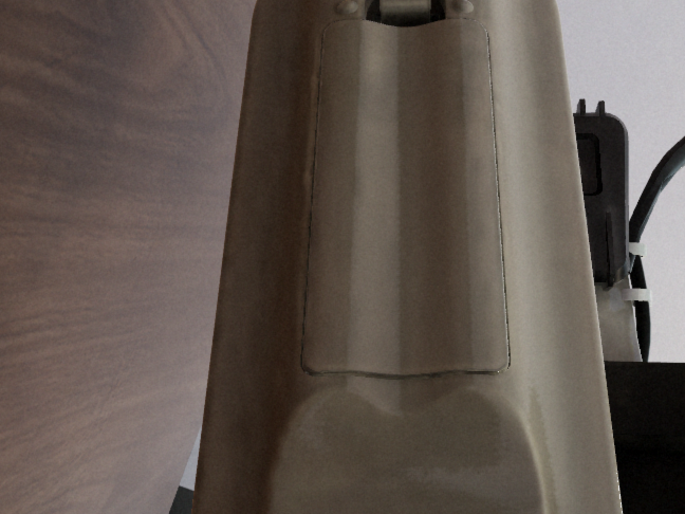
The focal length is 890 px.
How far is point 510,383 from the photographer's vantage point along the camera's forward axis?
0.099m

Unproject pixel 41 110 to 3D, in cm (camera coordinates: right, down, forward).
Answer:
(-7.3, -3.6, 22.5)

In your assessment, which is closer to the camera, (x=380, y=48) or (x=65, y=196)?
(x=380, y=48)

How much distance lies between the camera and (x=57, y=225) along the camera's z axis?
10.26 inches

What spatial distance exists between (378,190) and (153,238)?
25.7 cm

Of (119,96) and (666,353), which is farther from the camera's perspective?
(666,353)

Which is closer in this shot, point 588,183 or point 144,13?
point 588,183

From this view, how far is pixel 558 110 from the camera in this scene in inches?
5.04

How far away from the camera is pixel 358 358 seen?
10.1 centimetres

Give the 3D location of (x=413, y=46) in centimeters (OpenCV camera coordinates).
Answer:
(1.0, -3.0, 12.7)

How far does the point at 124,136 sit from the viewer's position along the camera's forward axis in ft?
0.939

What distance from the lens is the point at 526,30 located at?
135mm

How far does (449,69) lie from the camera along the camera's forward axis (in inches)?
4.81

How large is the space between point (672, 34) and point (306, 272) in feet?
2.199

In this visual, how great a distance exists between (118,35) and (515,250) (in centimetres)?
17.7

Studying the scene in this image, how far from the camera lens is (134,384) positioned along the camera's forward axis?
0.413m
